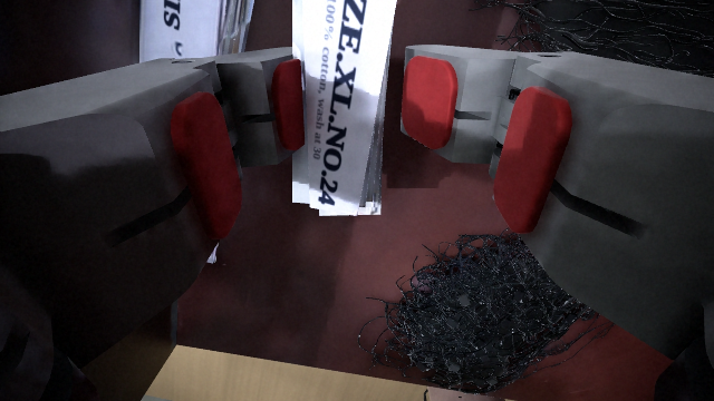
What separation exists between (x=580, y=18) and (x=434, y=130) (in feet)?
0.441

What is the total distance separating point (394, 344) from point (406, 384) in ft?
4.969

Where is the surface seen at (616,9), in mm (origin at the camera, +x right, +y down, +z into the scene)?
(140, -103, 162)

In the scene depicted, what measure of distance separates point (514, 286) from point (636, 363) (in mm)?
188

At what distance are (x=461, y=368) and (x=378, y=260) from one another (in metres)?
0.134

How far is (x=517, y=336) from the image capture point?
10.49 inches

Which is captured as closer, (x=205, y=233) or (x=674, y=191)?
(x=674, y=191)

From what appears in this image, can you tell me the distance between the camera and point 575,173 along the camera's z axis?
0.173ft

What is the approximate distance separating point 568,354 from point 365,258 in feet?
0.757

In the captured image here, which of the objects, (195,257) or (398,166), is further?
(398,166)

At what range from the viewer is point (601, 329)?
0.914 feet

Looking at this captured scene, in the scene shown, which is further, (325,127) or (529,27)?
(529,27)

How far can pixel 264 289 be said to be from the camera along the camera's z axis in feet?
0.834

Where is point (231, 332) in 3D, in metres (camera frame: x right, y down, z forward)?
(-0.115, 0.121, 0.276)

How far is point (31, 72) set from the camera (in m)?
0.097

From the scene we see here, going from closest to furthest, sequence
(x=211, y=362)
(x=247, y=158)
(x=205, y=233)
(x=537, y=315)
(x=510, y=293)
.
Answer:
(x=205, y=233) → (x=247, y=158) → (x=510, y=293) → (x=537, y=315) → (x=211, y=362)

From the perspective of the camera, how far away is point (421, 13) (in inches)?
6.64

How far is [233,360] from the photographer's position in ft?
4.735

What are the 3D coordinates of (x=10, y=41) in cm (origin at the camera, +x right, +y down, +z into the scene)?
(-10.2, -4.7, 8.9)

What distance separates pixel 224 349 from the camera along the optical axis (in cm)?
28.6

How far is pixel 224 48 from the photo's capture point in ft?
0.517

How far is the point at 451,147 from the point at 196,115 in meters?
0.080

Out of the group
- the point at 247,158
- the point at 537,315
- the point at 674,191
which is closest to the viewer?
the point at 674,191
